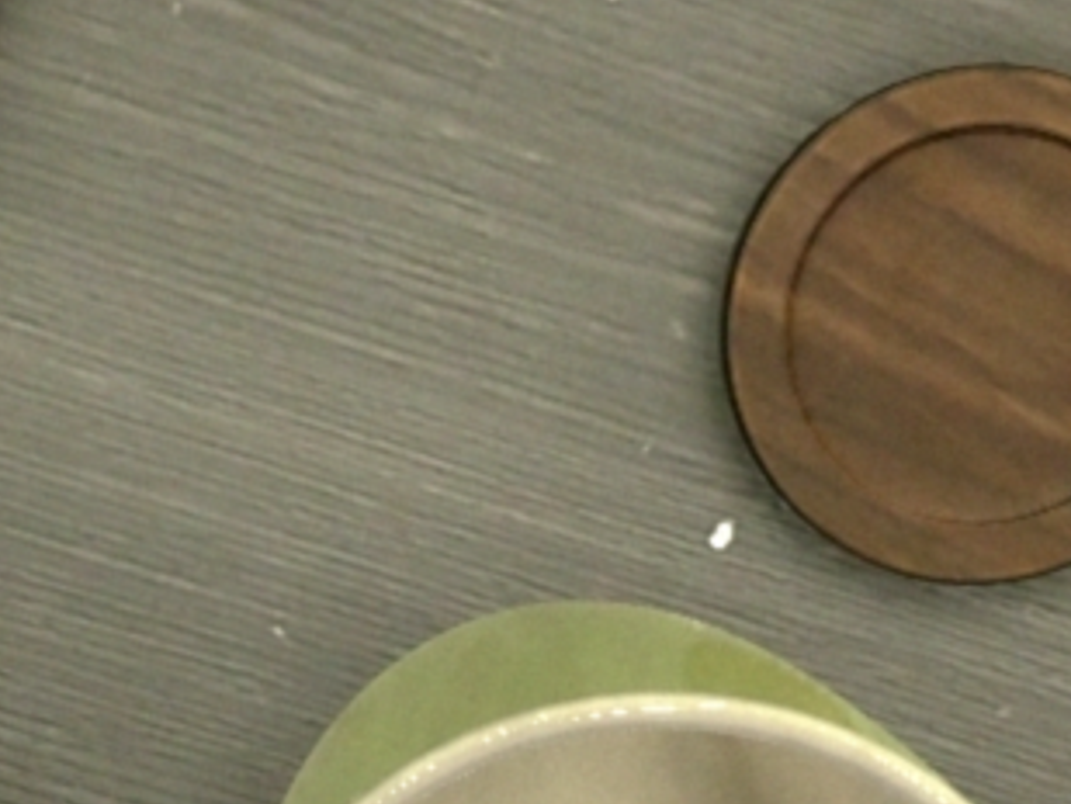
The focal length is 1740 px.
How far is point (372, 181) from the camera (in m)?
0.307
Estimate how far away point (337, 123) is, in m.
0.305
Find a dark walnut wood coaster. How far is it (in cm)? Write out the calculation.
Pixel: (875, 341)
Edge pixels: (980, 62), (980, 585)
Size in pixels = 585 − 62 = 523 px
Physical size ≈ 9.0 cm
Distance = focal length × physical size / size in pixels = 1740 × 9.0 / 523 = 29.9 cm
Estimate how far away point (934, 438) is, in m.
0.304
